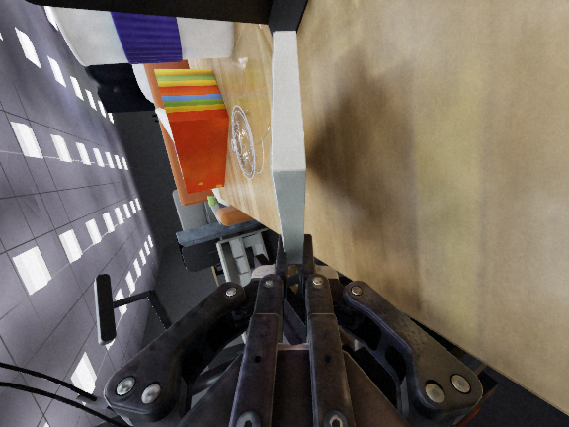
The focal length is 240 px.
Please report how much more distance separates the camera from the clear lid located at <246, 143> than from the white board book located at <284, 194>. Use millimetres.
Something like 210 mm.
How much is the distance from the surface at <518, 258> to the orange box located at <200, 118> in millimetres?
About 419 mm apart.
What distance separates the surface at <518, 258> from the camera in millimetres?
That's 77 mm.
Say whether the orange box located at <200, 118> is located less than 700 mm from the camera that shot this.
Yes
In this picture, how far from the camera is the surface at <261, 89> in millimetres?
Close to 248 mm.
